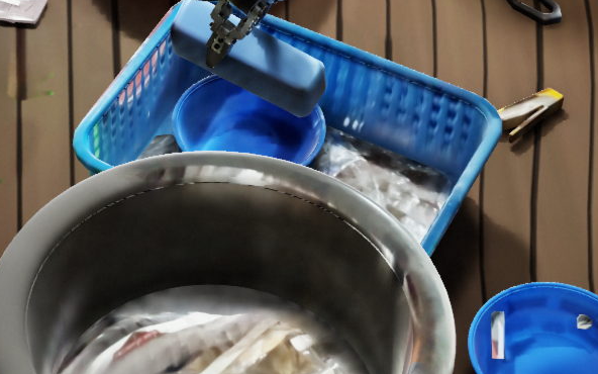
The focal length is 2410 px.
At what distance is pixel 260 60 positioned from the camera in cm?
220.7

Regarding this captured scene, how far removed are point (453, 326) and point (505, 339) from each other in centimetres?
36.6

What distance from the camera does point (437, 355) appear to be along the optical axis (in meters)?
2.172

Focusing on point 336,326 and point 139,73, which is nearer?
point 336,326

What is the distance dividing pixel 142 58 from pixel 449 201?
0.381 metres

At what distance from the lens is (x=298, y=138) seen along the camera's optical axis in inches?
107.29

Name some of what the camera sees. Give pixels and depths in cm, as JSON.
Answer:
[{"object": "blue bowl", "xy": [562, 349], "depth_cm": 255.9}]

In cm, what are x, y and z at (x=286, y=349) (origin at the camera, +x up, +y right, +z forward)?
(-15.5, -1.2, 229.9)

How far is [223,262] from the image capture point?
237.6 centimetres

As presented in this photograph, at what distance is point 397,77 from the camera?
266.0 centimetres

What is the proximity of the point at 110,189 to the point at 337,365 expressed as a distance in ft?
0.900

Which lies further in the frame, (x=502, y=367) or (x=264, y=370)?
(x=502, y=367)

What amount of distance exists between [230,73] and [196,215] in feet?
0.587

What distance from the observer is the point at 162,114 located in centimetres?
272.8

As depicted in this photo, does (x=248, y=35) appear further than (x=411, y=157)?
No

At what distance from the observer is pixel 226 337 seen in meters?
2.320

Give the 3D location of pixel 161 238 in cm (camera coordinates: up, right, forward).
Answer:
(-5.0, -13.4, 234.2)

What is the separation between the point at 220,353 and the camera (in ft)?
7.554
